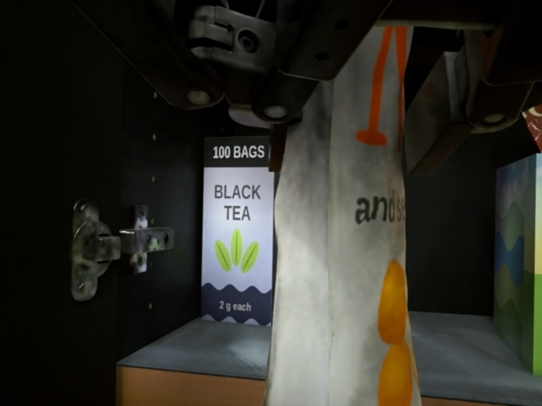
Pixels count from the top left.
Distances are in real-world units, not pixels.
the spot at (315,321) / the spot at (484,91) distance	7 centimetres
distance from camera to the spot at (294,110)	13 centimetres
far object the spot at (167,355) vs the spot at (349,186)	the spot at (167,355)
